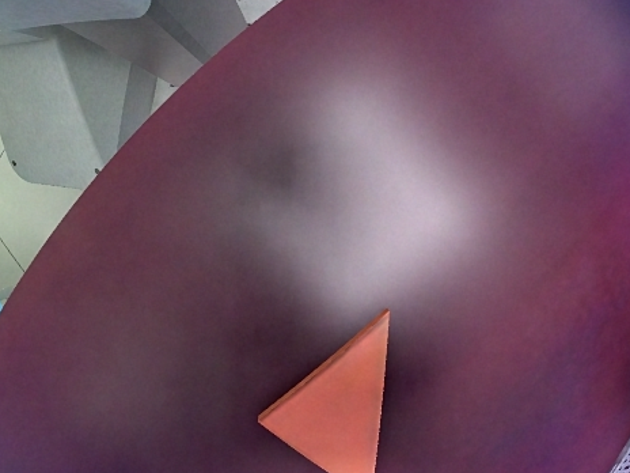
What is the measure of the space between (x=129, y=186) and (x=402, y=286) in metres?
0.105

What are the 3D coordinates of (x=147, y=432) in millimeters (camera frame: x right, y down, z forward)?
(-76, 88, 145)

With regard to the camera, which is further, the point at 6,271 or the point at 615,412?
the point at 6,271

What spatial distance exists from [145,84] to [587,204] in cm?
61.7

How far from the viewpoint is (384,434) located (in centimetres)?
14.4

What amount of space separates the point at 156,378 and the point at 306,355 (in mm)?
63

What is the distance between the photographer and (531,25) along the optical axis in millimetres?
115

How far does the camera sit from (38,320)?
0.449ft

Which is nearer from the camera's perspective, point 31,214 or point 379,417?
point 379,417

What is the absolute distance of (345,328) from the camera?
135mm

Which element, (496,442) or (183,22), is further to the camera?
(183,22)

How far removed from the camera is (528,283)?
13.2cm

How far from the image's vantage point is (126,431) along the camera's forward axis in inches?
5.74

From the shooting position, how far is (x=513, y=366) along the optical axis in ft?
0.455

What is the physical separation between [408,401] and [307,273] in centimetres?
6.7

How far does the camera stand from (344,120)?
0.123m

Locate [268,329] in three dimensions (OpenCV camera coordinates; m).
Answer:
(-0.017, 0.034, 0.136)
